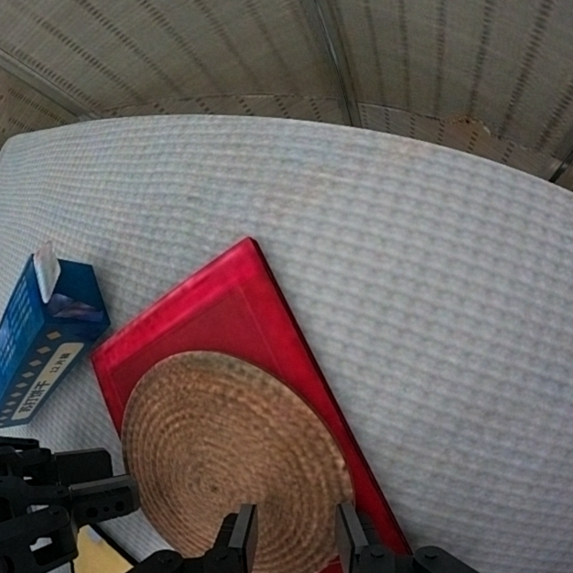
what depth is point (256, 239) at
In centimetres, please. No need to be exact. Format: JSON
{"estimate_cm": 18}
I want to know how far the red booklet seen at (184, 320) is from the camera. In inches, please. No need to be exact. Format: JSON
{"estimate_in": 7}
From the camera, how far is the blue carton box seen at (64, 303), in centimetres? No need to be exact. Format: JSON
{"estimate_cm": 17}
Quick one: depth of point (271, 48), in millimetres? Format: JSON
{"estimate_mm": 490}
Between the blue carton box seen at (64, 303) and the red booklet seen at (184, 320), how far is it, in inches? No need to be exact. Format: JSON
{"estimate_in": 3}
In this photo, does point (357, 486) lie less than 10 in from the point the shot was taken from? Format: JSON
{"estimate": true}
